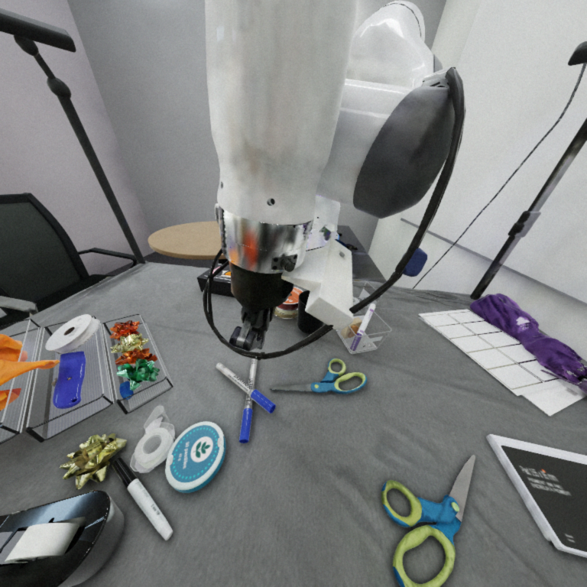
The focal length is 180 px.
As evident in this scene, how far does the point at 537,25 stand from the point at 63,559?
1838 mm

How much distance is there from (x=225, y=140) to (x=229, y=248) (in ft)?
0.242

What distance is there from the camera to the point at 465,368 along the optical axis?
0.448 m

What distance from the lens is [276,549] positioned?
0.214m

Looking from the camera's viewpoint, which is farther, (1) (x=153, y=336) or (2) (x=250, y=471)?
(1) (x=153, y=336)

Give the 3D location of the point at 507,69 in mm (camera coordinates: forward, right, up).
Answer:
(818, 964, 1009)

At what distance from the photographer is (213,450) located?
0.885 feet

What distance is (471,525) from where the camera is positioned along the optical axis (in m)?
0.239

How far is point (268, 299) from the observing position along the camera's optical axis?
0.651ft

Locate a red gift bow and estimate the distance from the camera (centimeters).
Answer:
(123, 330), 43.0 centimeters

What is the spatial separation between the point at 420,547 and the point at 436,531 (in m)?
0.027

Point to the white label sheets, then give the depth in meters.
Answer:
(479, 333), 0.554 meters

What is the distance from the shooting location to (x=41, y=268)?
0.973m

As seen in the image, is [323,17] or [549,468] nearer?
[323,17]

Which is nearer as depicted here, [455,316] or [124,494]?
[124,494]

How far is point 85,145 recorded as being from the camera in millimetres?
560

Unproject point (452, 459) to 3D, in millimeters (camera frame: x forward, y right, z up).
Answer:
(295, 259, -271)

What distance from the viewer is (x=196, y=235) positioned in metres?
1.240

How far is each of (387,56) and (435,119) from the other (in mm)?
207
